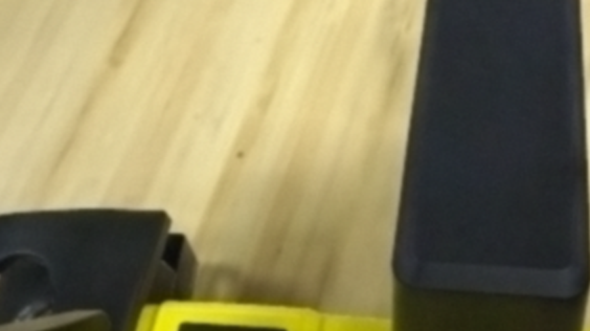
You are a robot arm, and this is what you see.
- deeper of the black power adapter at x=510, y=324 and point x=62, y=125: point x=62, y=125
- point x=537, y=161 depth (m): 0.13
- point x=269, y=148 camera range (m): 0.27
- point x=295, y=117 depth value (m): 0.27
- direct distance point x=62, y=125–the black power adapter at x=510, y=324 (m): 0.19
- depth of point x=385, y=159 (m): 0.26
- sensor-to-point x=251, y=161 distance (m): 0.27
